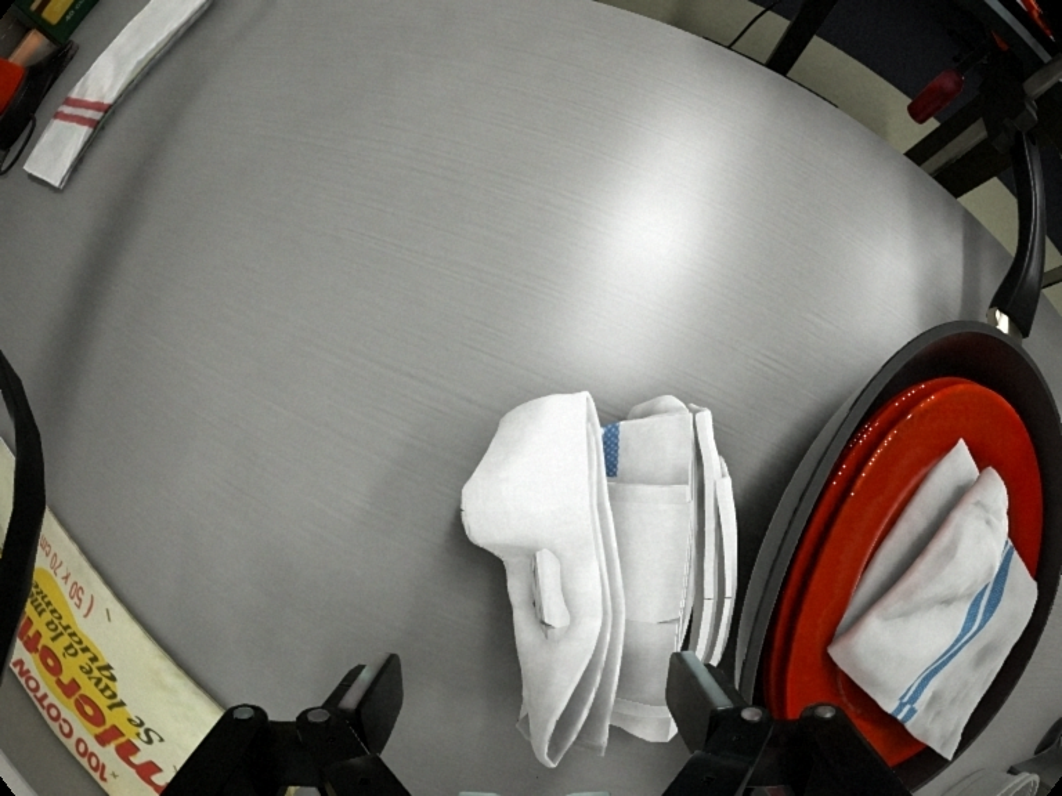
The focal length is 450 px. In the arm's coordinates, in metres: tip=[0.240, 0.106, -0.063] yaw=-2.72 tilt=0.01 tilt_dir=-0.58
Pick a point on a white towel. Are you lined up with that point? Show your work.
White towel: pixel (577, 543)
Going straight down, the gripper lands at: (533, 645)
Error right in the image ≈ 0.015 m
Error up in the image ≈ 0.041 m
Image right, in the arm's axes = (cos(yaw), sin(yaw)) = (cos(-2.72), sin(-2.72)) = (-0.912, -0.409)
Image up, in the arm's axes = (-sin(yaw), cos(yaw)) = (0.409, -0.912)
Move = error right · image right + error up · image up = 0.015 · (-0.912, -0.409) + 0.041 · (0.409, -0.912) = (0.003, -0.044) m
Target = tip + move = (0.240, 0.106) + (0.003, -0.044) = (0.243, 0.062) m
Distance to move = √(0.003² + (-0.044)²) = 0.044 m
Lined up (within 0.02 m)? 0.044 ≥ 0.02, so no
